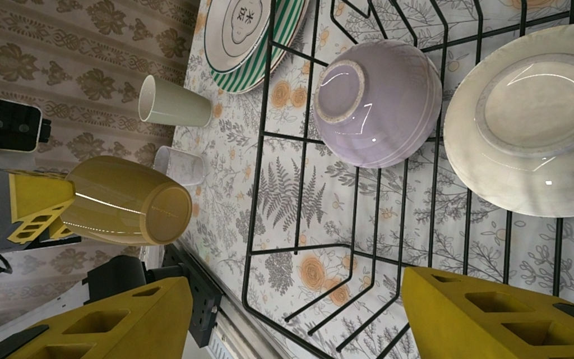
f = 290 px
From the viewpoint of this photo, the mustard yellow cup @ (111, 208) is 21 cm away.
The mustard yellow cup @ (111, 208) and the black wire dish rack @ (251, 310) are 14 cm apart.
Of the black wire dish rack @ (251, 310) and pixel (115, 283), the shallower in depth is the black wire dish rack @ (251, 310).
